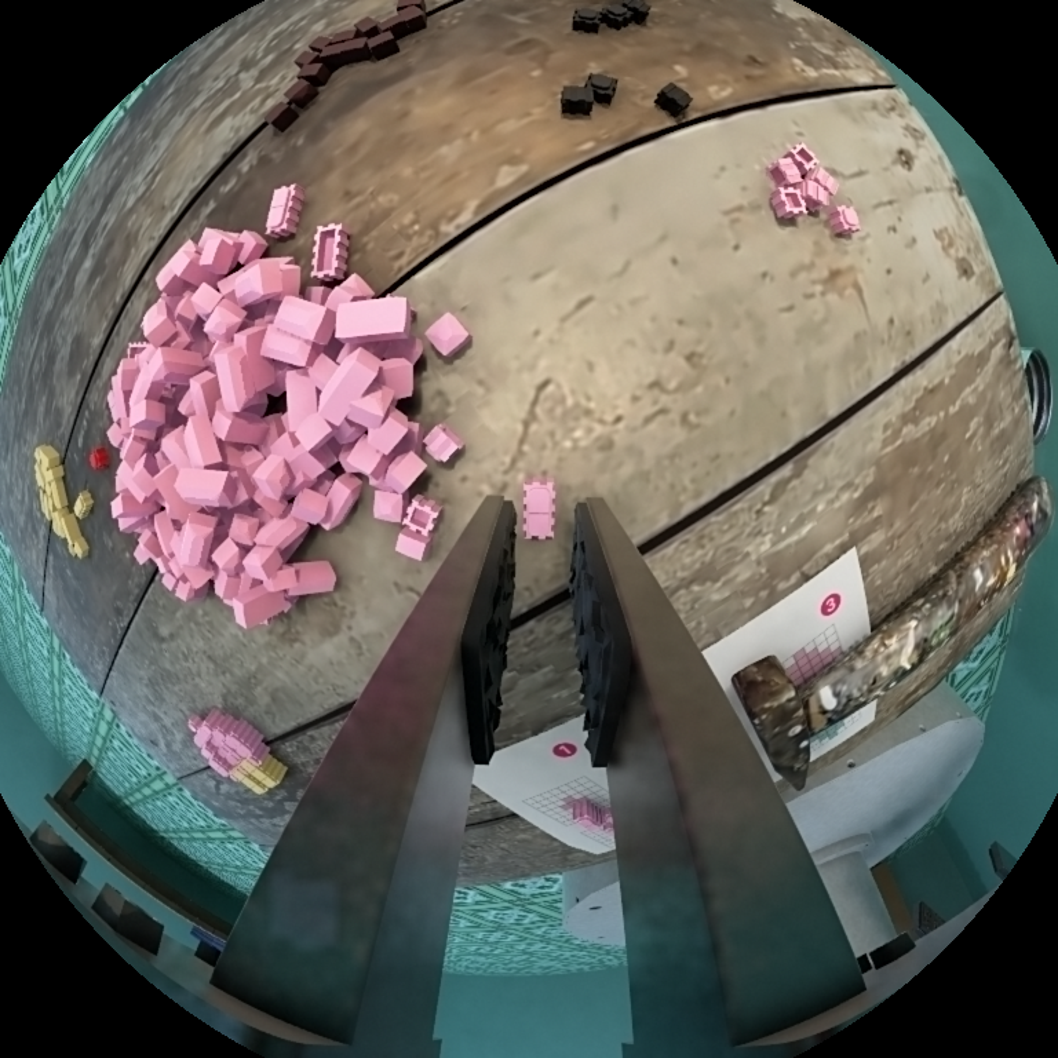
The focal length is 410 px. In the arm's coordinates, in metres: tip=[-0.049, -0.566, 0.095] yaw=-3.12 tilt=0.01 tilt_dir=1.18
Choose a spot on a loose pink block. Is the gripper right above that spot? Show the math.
Loose pink block: pixel (536, 515)
Where the gripper would land: (543, 528)
Gap right in the picture: about -0.002 m
Gap up in the picture: about 0.003 m
Picture right, in the arm's axes = (cos(yaw), sin(yaw)) = (cos(-3.12), sin(-3.12)) = (-1.000, -0.022)
Picture up, in the arm's axes = (-sin(yaw), cos(yaw)) = (0.022, -1.000)
Move = gap right * picture right + gap up * picture up = -0.002 * (-1.000, -0.022) + 0.003 * (0.022, -1.000) = (0.002, -0.003) m
Goal = tip + move = (-0.049, -0.566) + (0.002, -0.003) = (-0.047, -0.569) m
Distance to move = sqrt(0.002^2 + (-0.003)^2) = 0.004 m
Lined up (within 0.02 m)? 0.004 < 0.02, so yes
